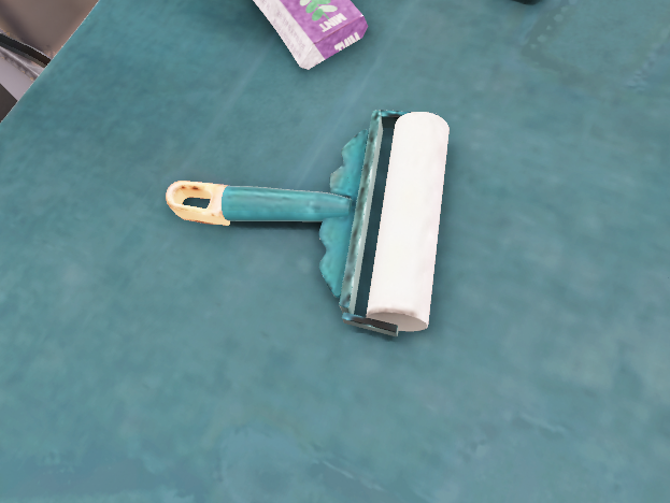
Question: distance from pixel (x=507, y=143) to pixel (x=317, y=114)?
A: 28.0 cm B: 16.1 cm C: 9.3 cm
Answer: B

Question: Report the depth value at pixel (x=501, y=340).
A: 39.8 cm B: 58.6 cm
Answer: A

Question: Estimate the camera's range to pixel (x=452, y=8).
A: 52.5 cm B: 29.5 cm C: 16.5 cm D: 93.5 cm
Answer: A

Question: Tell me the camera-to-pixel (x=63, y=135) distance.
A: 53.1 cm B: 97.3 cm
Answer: A

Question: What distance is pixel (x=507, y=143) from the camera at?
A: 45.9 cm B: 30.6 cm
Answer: A

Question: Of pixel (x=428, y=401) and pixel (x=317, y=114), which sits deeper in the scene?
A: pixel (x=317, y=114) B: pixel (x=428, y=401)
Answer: A

